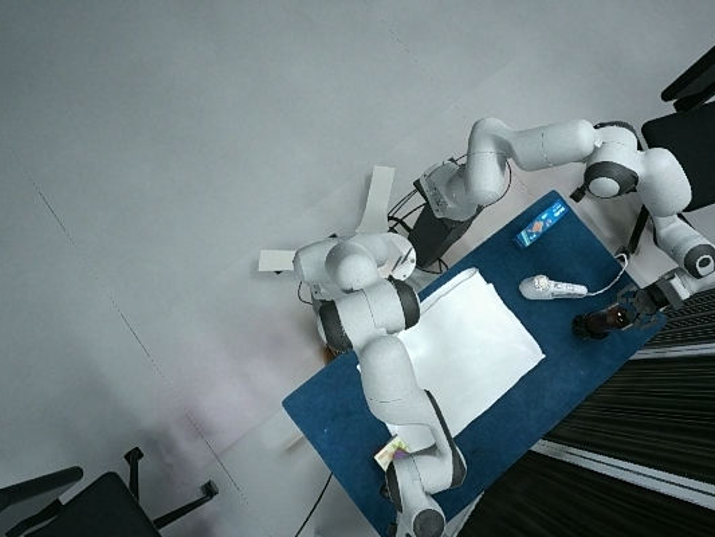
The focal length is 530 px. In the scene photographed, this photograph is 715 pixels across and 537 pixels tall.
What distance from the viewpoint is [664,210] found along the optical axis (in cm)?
129.8

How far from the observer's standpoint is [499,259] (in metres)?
1.79

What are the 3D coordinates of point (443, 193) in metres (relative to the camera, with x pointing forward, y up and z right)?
(1.724, 0.245, 0.283)

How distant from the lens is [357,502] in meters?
1.59

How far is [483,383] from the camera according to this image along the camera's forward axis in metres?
1.69

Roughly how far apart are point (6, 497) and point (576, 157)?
1600mm

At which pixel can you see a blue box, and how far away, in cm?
(530, 232), 177.0 cm

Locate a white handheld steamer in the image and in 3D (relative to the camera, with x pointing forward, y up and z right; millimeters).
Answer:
[578,290], at (1686, -72, 716)

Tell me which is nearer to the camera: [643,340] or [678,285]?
[678,285]

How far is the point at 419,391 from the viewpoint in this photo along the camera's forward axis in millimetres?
1076

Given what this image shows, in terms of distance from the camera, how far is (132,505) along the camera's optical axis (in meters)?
1.74

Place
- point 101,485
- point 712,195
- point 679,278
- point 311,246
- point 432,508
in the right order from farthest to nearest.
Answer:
point 712,195 → point 101,485 → point 679,278 → point 311,246 → point 432,508

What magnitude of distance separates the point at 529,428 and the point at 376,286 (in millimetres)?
904

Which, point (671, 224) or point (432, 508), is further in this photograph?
point (671, 224)

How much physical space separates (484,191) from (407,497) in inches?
31.36

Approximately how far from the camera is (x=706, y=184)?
2124 millimetres

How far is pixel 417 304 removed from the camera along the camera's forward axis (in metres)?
1.08

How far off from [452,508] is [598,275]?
2.989 ft

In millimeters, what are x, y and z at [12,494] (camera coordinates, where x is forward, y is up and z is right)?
(1278, -544, -828)

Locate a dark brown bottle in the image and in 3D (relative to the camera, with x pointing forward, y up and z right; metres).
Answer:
(611, 318), at (1.524, -0.147, 0.742)
